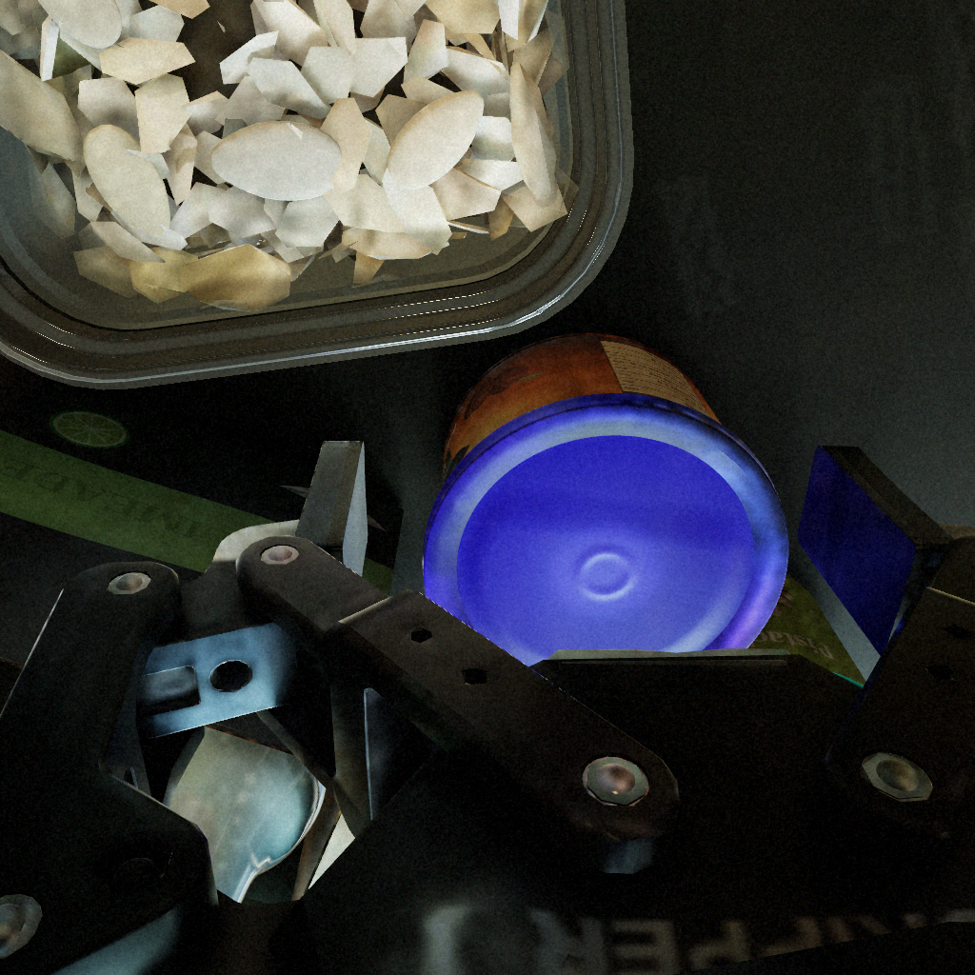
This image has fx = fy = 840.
Distance from the claw tips to the seed @ (141, 193) is estimated at 111 mm.
Distance from the claw tips to the surface at (656, 387) is estimated at 45 mm.
Distance from the claw tips to the surface at (957, 244) is estimated at 140 mm.
Distance from the claw tips to the surface at (952, 206) is estimated at 139 mm.
